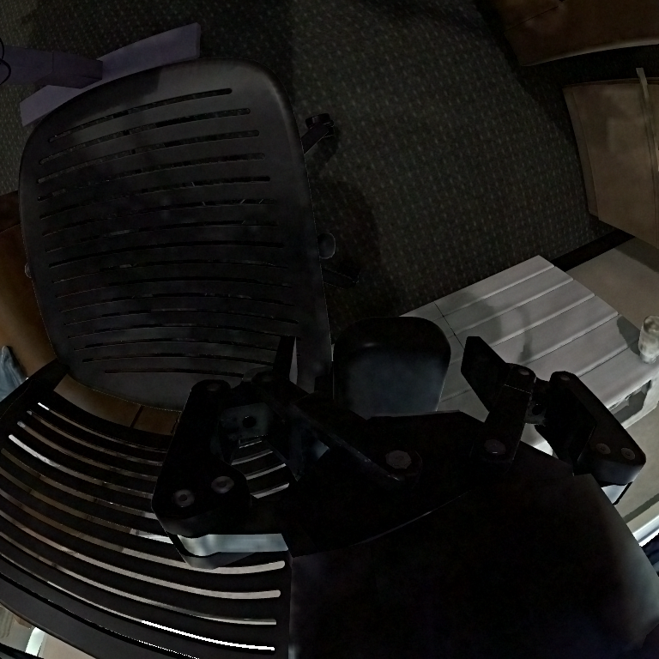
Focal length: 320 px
> How far from the camera would you say the spot at pixel (126, 65) is?
approx. 47.8 cm
> Please report the distance between the lens and the spot at pixel (513, 262).
approx. 84.6 cm
> What's the distance between the spot at pixel (224, 539) and the spot at pixel (456, 390)?
approx. 50.4 cm
> Find the real distance, not the image one, between the spot at pixel (570, 111) and the spot at pixel (513, 262).
approx. 50.5 cm
> From the camera's point of view, is the spot at pixel (641, 338) or the spot at pixel (570, 111) farther away?
the spot at pixel (570, 111)
> the depth at the spot at pixel (465, 293)?
approx. 70.3 cm
